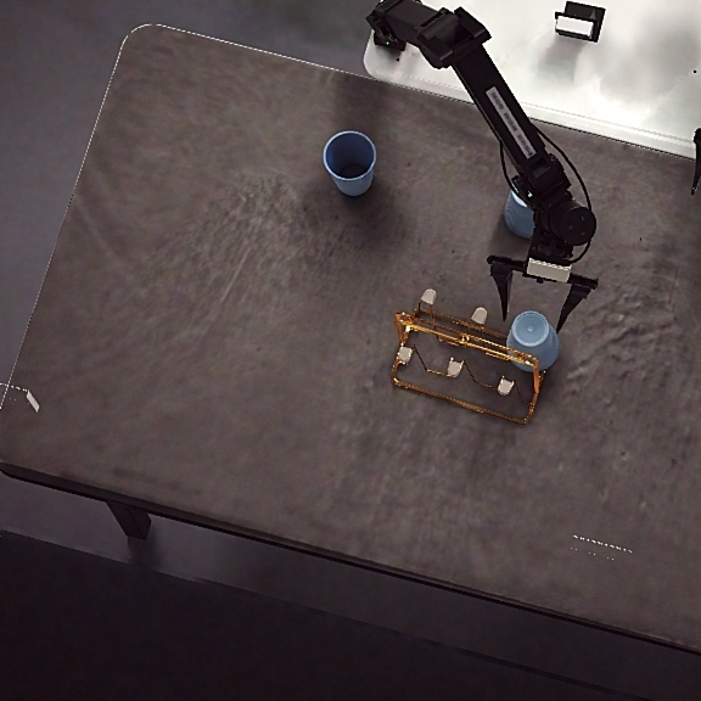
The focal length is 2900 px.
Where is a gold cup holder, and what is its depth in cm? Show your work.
Position in the image: (454, 368)
Opposite edges: (396, 331), (542, 379)
Apparent size = √((542 − 396)² + (379 − 331)²) = 154 px
Actual size ≈ 24.4 cm
Distance from the camera = focal length × actual size ÷ apparent size = 2900 × 24.4 ÷ 154 = 459.5 cm
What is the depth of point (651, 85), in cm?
473.4
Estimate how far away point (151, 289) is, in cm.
466.4
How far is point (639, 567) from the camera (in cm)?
451.0
